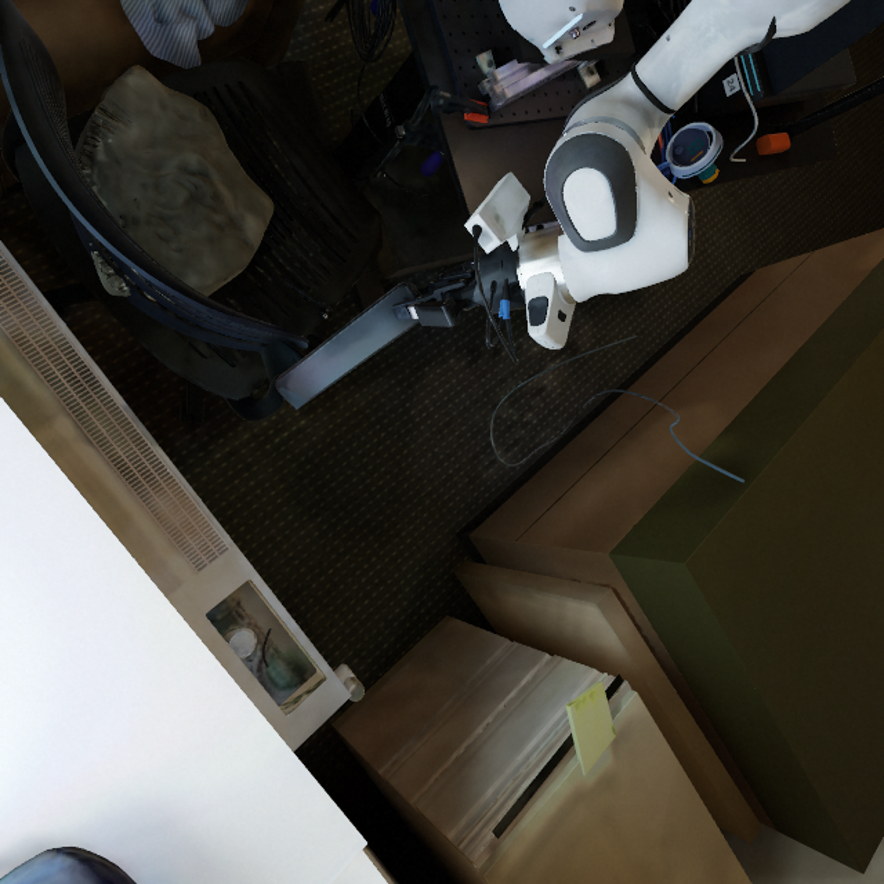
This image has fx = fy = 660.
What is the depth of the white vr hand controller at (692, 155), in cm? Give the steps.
True span: about 9.6 cm
Edges: (689, 176), (698, 121)
Apparent span = sqrt((698 - 689)^2 + (176 - 121)^2) = 56 px
Distance = focal length * true span / apparent span = 660 * 9.6 / 56 = 113.1 cm
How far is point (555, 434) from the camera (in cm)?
192.0
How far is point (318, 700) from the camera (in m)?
0.99
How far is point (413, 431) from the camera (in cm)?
170.5
